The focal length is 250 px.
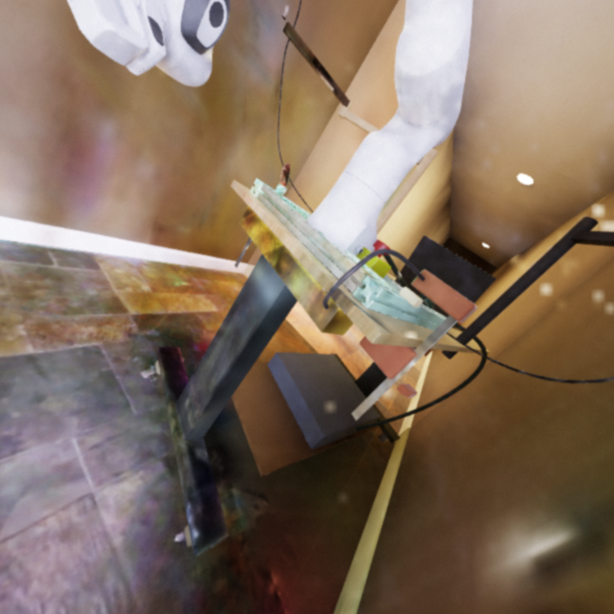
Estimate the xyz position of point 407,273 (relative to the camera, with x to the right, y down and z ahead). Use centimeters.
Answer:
(47.0, -14.9, 112.5)

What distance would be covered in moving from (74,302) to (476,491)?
1464 millimetres

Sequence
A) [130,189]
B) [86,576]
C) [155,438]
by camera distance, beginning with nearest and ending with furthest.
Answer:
[86,576] → [155,438] → [130,189]

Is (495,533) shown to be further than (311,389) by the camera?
No

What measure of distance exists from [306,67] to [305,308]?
5.342 ft

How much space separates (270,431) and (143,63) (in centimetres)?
96.5

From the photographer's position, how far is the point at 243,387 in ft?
3.227

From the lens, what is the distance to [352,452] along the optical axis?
1175mm

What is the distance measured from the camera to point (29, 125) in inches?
35.32

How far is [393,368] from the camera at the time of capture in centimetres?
42.7

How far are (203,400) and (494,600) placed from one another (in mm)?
692

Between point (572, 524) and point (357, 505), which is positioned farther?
point (357, 505)

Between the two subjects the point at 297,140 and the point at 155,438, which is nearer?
the point at 155,438

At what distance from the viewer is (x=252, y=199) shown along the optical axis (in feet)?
1.949

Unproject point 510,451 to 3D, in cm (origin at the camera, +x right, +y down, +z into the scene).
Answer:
(52.7, 37.7, 60.2)

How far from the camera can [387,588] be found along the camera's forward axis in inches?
22.50

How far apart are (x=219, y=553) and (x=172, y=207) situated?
150.0 cm

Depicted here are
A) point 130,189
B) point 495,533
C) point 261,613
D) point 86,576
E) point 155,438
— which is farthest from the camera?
point 130,189

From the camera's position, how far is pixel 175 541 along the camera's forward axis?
0.595 meters

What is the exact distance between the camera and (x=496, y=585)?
1.248 feet

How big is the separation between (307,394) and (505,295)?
774mm

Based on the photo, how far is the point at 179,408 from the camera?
76.2cm

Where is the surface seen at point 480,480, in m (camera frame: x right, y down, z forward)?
(0.453, 0.455, 0.604)
